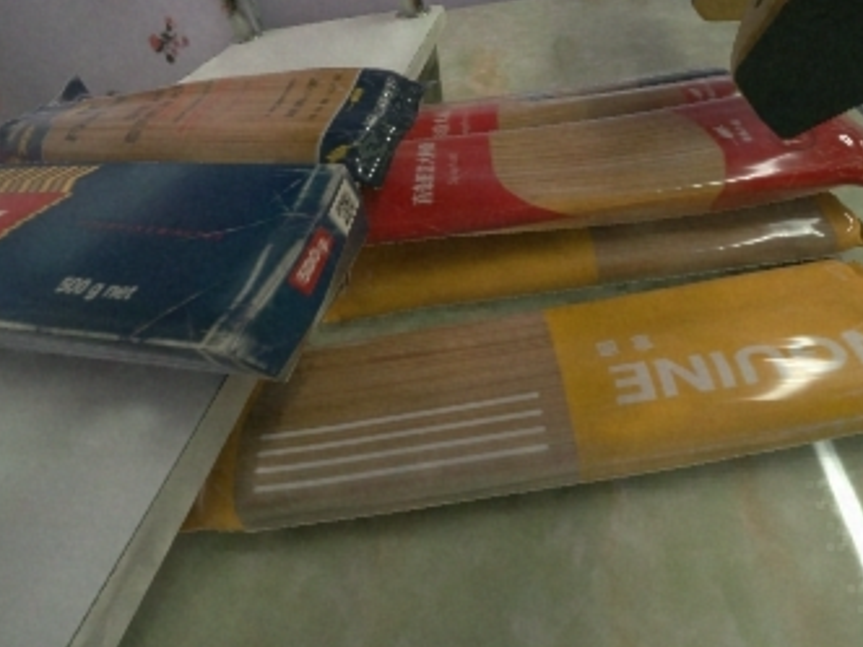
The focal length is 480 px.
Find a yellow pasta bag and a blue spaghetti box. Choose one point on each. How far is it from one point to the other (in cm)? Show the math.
Yellow pasta bag: pixel (450, 432), depth ≈ 17.8 cm
Blue spaghetti box: pixel (243, 271), depth ≈ 12.9 cm
Difference across the image ≈ 7.8 cm
Depth difference = 17.8 - 12.9 = 4.9 cm
Distance = √(difference across the image² + depth difference²) = √(7.8² + 4.9²) = 9.2 cm
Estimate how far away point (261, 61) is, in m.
0.380
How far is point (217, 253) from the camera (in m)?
0.135
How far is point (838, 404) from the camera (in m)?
0.164
